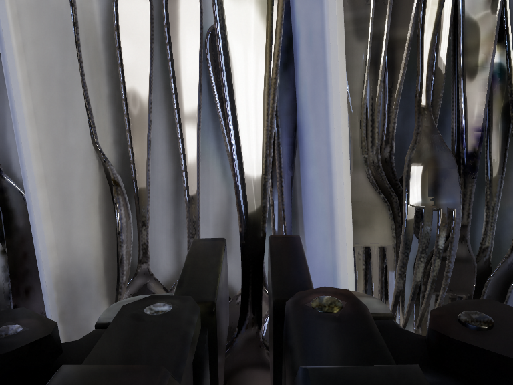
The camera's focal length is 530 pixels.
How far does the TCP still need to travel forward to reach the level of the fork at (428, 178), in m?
About 0.066 m
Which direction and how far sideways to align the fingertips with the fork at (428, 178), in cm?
6.1 cm to the right
